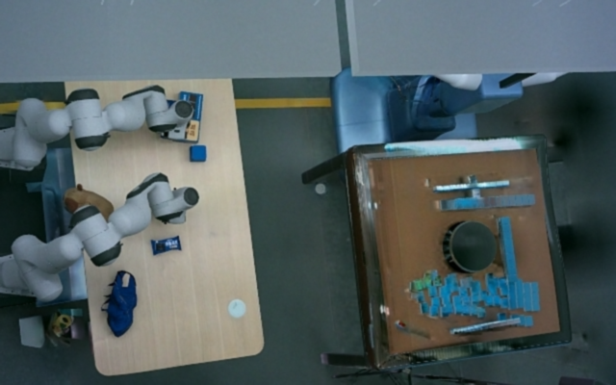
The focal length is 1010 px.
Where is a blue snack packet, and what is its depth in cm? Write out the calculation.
Position in the image: (173, 243)
Edges: (152, 247), (179, 242)
Size in the image = sqrt((179 - 152)^2 + (247 - 242)^2) = 27 px
Actual size ≈ 11.5 cm
Distance = focal length * actual size / size in the image = 1010 * 11.5 / 27 = 430.2 cm
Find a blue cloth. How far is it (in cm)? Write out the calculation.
Position in the image: (126, 303)
Edges: (106, 300), (134, 307)
Size in the image = sqrt((134 - 106)^2 + (307 - 300)^2) = 29 px
Actual size ≈ 11.7 cm
Distance = focal length * actual size / size in the image = 1010 * 11.7 / 29 = 407.5 cm
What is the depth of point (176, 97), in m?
4.247
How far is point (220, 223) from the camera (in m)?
4.232
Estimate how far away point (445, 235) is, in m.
4.483
